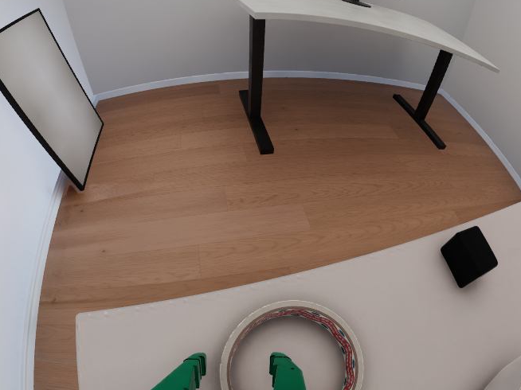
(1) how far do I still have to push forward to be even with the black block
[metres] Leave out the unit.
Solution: 0.038
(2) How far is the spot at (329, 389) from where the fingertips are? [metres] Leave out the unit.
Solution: 0.080
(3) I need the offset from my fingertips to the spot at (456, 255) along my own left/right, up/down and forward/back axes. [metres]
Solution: right: 0.204, up: 0.041, forward: 0.050
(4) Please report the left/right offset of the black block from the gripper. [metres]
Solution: right: 0.217
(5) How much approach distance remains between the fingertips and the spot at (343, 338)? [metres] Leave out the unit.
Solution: 0.023
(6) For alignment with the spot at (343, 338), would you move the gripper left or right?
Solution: right
